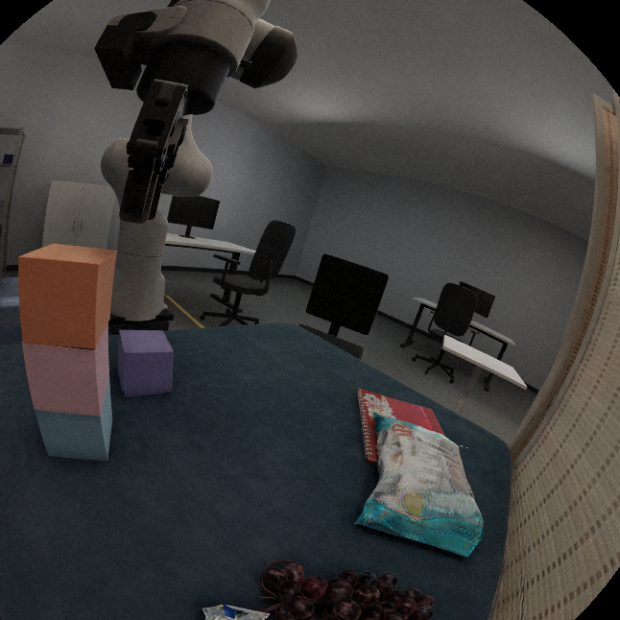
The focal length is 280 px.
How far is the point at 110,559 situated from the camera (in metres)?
0.114

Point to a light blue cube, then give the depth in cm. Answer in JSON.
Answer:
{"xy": [83, 441], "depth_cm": 18.5}

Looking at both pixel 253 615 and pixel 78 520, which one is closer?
pixel 253 615

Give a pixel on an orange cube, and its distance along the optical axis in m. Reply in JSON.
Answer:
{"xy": [72, 292], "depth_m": 0.149}

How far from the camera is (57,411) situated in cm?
16.3

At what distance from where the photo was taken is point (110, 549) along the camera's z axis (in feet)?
0.399

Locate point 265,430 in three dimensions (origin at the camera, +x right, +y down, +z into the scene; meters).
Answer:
(-0.059, 0.163, 0.352)

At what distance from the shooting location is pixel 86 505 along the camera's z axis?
14.7cm

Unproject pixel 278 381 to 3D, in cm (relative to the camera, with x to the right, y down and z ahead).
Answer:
(-5.6, 13.0, 49.4)

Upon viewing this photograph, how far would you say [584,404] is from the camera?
289mm

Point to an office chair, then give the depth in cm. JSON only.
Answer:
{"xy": [340, 292], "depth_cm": 171.1}

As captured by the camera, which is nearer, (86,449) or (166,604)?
(166,604)

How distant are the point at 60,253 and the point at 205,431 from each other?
26.2cm

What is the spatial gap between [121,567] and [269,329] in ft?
2.124

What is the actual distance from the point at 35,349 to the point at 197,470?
0.202m

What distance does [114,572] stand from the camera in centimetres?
10.5

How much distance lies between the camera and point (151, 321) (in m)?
0.559

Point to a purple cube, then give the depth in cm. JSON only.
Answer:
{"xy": [149, 360], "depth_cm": 31.9}

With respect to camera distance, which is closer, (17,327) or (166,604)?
(166,604)

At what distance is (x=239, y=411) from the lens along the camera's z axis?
1.229ft

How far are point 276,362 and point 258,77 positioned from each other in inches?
19.88
